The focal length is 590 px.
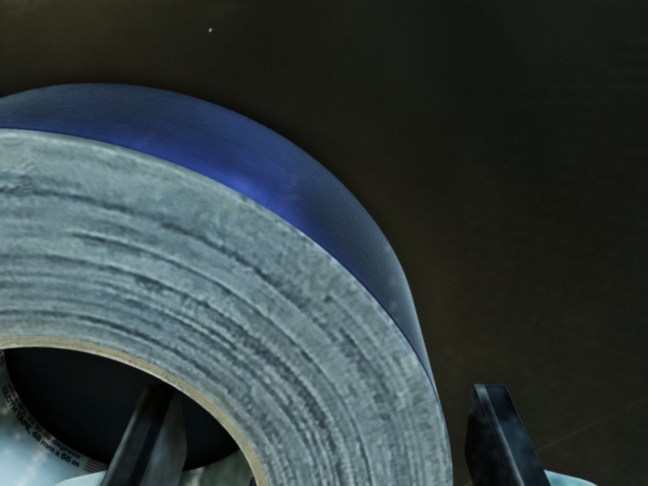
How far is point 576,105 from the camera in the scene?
13.4 cm

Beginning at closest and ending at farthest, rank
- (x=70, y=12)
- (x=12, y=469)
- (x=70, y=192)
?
(x=70, y=192) < (x=70, y=12) < (x=12, y=469)

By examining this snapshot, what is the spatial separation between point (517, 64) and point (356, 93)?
1.43 inches

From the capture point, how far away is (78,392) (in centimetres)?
16.8

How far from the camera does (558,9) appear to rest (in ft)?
0.415

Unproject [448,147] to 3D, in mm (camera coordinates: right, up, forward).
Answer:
(29, 22, 139)

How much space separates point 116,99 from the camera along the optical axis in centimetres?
11.6

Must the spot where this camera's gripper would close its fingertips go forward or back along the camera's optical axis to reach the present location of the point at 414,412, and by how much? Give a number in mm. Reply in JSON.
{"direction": "back", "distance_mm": 35}

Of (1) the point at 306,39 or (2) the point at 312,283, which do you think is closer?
(2) the point at 312,283

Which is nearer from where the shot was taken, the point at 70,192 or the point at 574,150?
the point at 70,192

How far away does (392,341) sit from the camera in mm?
104

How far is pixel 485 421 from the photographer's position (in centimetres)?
12.3

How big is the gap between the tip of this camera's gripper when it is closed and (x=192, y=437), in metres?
0.053

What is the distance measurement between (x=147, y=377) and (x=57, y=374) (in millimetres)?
26

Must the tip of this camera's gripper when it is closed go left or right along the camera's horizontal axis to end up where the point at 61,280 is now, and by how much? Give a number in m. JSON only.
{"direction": "left", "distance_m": 0.045}

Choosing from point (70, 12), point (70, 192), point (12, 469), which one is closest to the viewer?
point (70, 192)

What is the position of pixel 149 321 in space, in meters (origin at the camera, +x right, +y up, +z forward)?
(-0.031, -0.014, 0.103)

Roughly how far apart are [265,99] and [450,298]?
2.74 inches

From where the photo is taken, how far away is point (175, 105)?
0.122 m

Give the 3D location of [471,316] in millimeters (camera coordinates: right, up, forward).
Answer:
(39, -20, 157)

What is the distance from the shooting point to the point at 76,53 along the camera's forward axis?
0.131 meters

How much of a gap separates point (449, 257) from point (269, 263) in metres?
0.066

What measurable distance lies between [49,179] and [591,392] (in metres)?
0.149

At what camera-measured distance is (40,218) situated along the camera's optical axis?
0.095m

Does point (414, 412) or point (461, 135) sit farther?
point (461, 135)

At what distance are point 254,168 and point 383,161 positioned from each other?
4.3 centimetres

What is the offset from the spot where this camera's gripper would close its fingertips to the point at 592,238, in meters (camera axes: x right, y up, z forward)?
(0.067, 0.039, 0.003)
